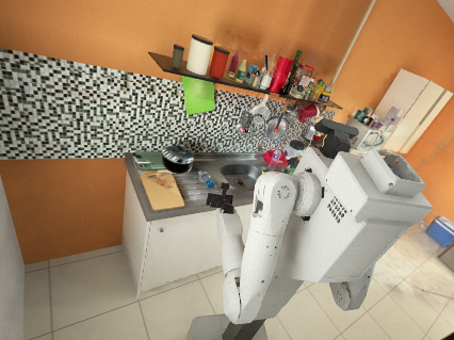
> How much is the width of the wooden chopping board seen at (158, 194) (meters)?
~0.20 metres.
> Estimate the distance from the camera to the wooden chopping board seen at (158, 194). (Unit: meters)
~1.41 metres.
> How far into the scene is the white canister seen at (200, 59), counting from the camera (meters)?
~1.24 metres.
